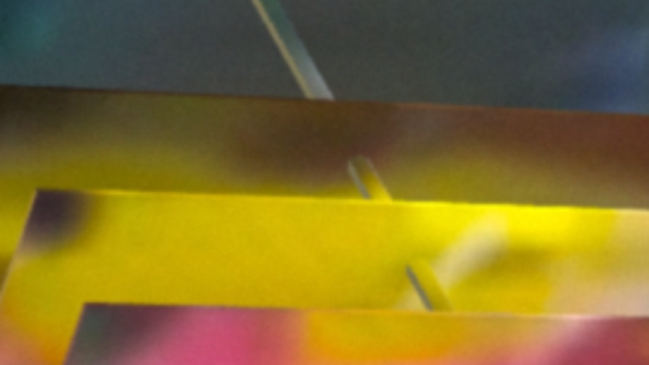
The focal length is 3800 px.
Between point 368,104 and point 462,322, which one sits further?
point 368,104

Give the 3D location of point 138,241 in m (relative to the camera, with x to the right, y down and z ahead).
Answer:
(-0.021, 0.007, 0.426)

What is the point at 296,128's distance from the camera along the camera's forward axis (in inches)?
17.85

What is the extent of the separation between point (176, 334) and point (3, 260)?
5.2 centimetres

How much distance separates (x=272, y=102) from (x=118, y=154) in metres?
0.02

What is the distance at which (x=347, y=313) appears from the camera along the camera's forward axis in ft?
1.34

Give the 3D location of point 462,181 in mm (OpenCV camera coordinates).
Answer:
(17, 0, 464)

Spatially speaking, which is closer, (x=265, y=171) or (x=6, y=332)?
(x=6, y=332)

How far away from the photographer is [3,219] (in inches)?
17.66

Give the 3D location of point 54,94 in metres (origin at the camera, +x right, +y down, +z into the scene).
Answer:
(-0.031, -0.010, 0.442)

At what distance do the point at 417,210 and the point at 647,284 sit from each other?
3.3 centimetres

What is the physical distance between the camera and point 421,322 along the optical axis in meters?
0.41

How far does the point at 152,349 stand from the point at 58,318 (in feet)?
0.09

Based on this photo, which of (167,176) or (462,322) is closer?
(462,322)

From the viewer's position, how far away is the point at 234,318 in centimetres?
40.6

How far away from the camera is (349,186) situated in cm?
46.0

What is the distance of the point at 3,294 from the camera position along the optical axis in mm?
425

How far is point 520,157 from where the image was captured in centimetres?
46.4

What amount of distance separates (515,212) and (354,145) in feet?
0.09

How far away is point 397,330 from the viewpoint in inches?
16.23

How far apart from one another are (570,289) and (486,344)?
0.106 feet
